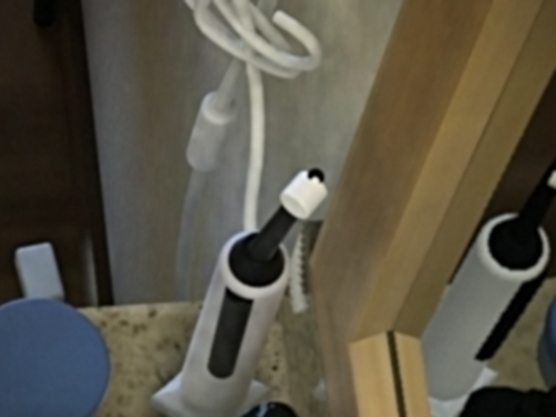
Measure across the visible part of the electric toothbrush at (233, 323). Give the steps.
Actual span ≈ 2.7 cm
Edges: (201, 312), (267, 335)
Span in the image = √((267 - 201)² + (335 - 312)²) = 70 px
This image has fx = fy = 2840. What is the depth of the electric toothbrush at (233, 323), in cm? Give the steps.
Distance = focal length × actual span / span in the image = 2840 × 2.7 / 70 = 109.5 cm
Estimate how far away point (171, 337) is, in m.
1.21
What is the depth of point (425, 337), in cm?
99.9
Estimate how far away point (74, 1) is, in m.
2.13
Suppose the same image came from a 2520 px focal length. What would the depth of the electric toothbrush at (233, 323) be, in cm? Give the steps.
Distance = focal length × actual span / span in the image = 2520 × 2.7 / 70 = 97.2 cm
